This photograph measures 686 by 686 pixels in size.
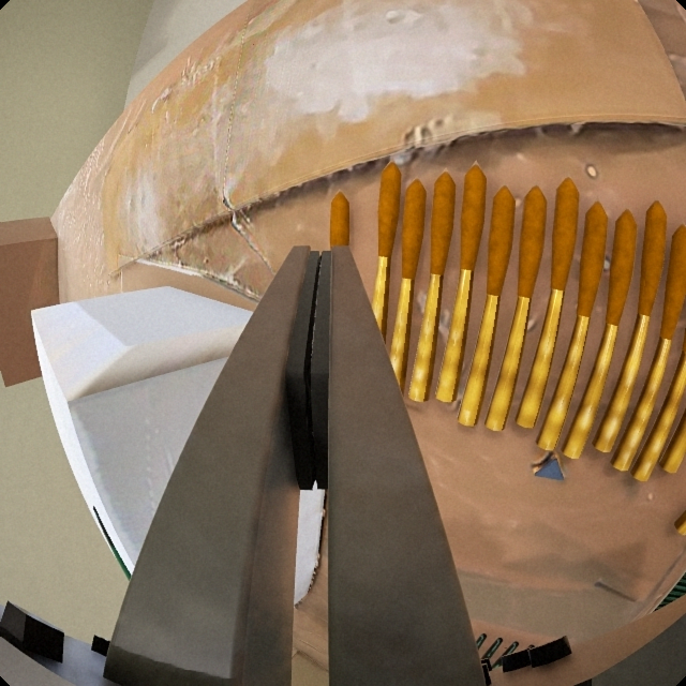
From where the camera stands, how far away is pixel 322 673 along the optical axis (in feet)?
0.684

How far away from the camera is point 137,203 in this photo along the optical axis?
178mm

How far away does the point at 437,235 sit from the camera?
8.0cm

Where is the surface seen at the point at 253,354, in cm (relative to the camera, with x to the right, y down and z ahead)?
(-1.0, 0.1, 3.5)

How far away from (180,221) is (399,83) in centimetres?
12.6

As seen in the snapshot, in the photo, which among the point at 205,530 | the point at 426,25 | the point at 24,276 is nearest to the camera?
the point at 205,530

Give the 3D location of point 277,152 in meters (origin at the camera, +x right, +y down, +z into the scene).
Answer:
(-0.024, -0.070, 0.105)

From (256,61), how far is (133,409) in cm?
14.1

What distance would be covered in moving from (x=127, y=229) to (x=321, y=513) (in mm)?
226

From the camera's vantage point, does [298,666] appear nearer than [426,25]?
No

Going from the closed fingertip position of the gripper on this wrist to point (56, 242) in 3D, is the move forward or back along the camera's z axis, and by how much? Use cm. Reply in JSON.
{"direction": "forward", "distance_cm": 34.1}

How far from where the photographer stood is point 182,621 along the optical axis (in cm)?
1.2

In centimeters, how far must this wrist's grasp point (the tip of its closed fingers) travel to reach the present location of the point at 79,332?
9.0

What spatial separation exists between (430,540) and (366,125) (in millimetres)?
103

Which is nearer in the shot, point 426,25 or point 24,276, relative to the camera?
point 426,25

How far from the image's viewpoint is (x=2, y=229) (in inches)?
14.61

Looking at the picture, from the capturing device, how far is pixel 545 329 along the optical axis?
0.071 meters

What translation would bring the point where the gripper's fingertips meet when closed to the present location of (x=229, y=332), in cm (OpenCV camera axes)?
(-3.3, 0.7, 3.0)

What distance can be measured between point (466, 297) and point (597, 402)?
0.045 meters

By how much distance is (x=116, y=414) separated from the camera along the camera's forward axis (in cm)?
6.5

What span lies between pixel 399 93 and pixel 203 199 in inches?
3.99

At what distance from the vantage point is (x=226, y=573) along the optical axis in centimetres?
1.6

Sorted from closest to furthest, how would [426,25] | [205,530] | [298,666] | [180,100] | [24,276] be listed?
[205,530], [426,25], [180,100], [298,666], [24,276]

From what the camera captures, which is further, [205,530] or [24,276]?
[24,276]

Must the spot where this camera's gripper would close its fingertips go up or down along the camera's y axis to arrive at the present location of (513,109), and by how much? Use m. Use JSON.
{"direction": "up", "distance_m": 0.048}

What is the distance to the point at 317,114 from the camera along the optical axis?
92 millimetres

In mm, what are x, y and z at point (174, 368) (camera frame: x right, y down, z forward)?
(-44, 7, 78)
